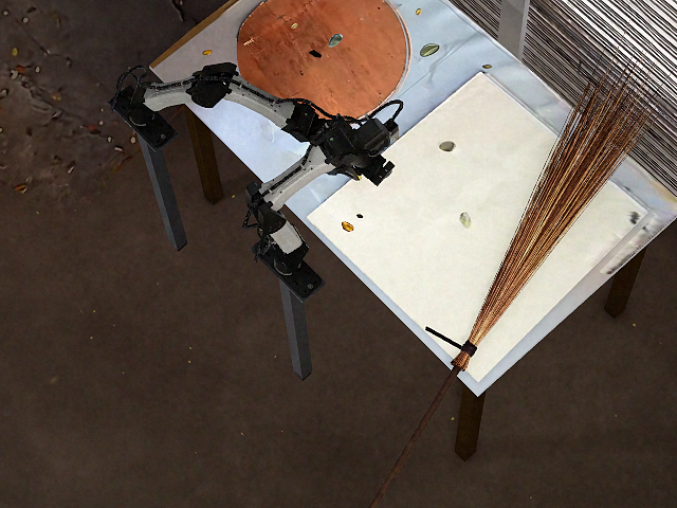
- distance camera to the point at (x=245, y=30) (metres): 4.60
- the point at (x=530, y=285) z-depth (metres): 4.26
- the point at (x=469, y=138) depth from viewpoint (metres): 4.44
- the point at (x=574, y=265) range from camera (metres): 4.28
- estimated 3D distance, the point at (x=334, y=47) to the point at (x=547, y=222) (metres): 0.81
- the point at (x=547, y=222) depth from viewpoint (metres): 4.25
